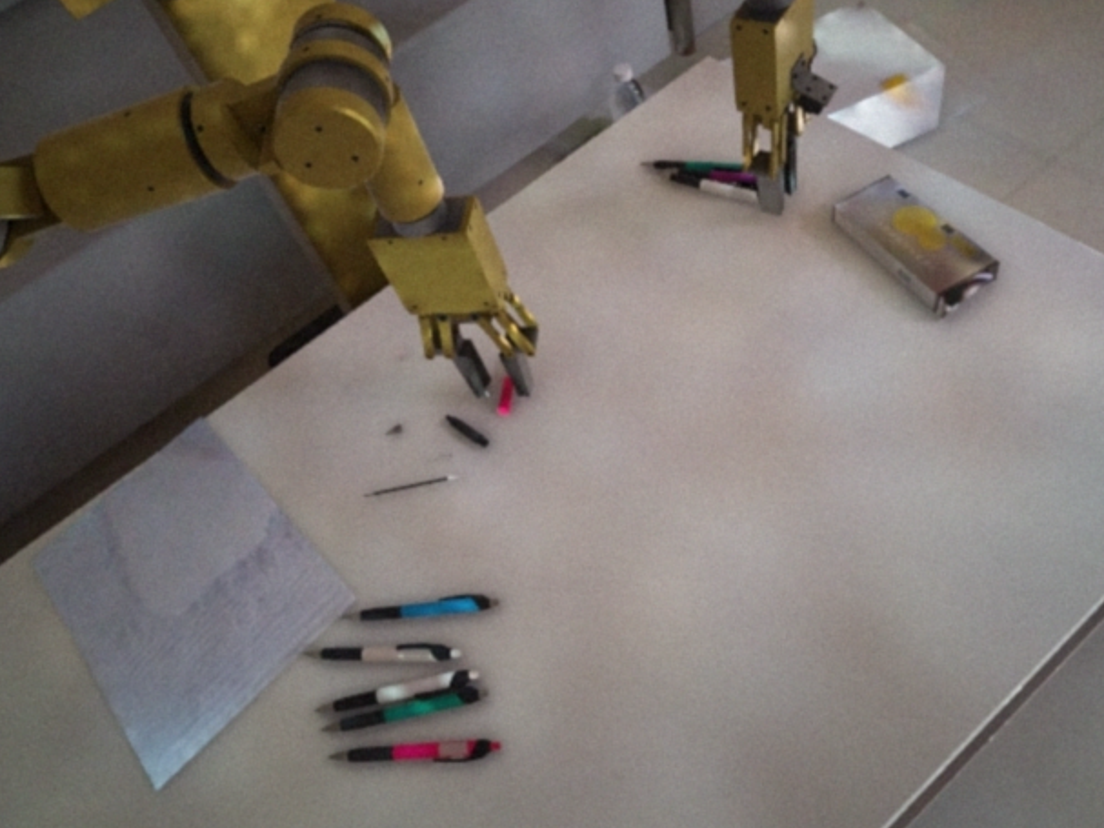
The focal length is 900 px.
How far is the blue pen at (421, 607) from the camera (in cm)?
78.5
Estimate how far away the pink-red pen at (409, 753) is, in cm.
72.2
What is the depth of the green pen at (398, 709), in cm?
72.1
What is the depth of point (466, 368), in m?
0.823
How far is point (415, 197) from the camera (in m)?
0.634
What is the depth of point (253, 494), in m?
0.872
